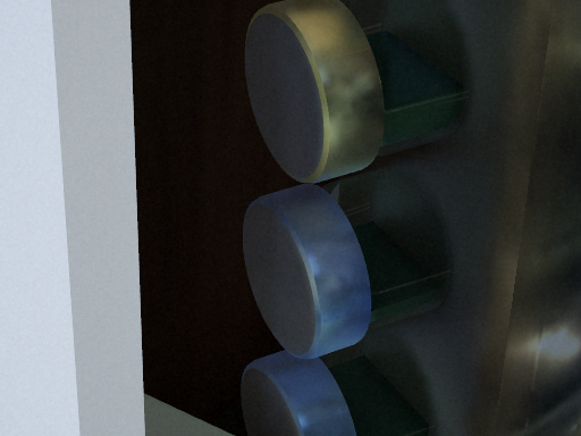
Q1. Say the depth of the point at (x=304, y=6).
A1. 35 centimetres

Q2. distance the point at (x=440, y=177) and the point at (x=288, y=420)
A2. 8 centimetres

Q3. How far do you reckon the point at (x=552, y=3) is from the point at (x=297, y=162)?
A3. 8 centimetres

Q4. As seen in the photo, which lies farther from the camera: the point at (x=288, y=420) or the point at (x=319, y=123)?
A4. The point at (x=288, y=420)

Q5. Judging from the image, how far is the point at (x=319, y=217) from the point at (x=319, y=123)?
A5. 4 centimetres

